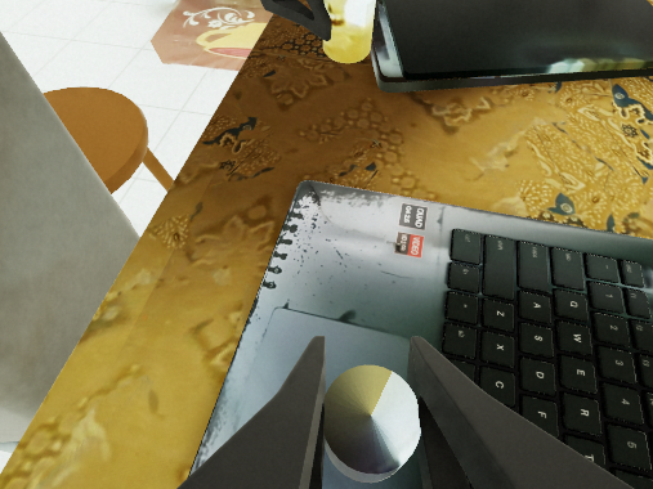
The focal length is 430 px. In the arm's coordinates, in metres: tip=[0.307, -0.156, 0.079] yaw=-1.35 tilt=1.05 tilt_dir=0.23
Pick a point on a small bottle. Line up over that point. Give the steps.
Small bottle: pixel (352, 26)
Where the gripper would land: (356, 426)
Error right in the picture ~ 0.003 m
Error up in the picture ~ 0.210 m
Picture right, in the arm's axes = (cos(yaw), sin(yaw)) = (cos(-1.35), sin(-1.35)) = (0.219, -0.976)
Picture up, in the arm's axes = (-sin(yaw), cos(yaw)) = (0.976, 0.219)
Move = error right * picture right + error up * picture up = 0.003 * (0.219, -0.976) + 0.210 * (0.976, 0.219) = (0.206, 0.043) m
Target = tip + move = (0.307, -0.156) + (0.206, 0.043) = (0.513, -0.113) m
Distance to move = sqrt(0.206**2 + 0.043**2) = 0.210 m
Lined up to begin with (within 0.02 m)? 0.210 >= 0.02, so no
